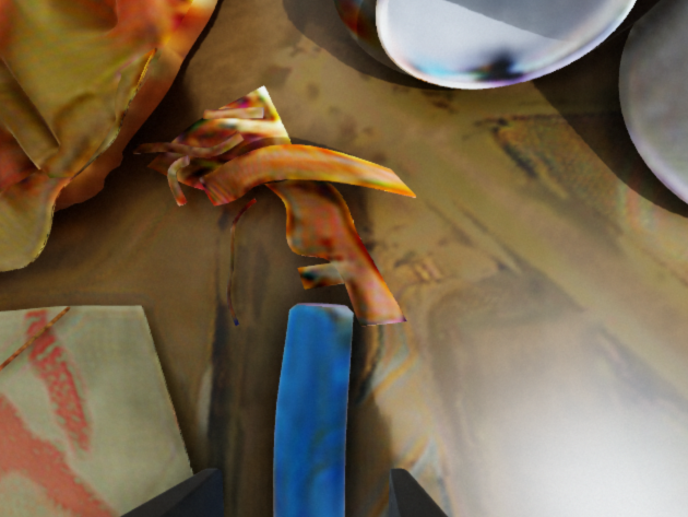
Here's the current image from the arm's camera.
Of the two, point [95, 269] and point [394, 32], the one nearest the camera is point [394, 32].
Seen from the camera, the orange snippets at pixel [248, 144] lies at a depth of 8.7 centimetres.
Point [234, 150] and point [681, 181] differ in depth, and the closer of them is point [681, 181].
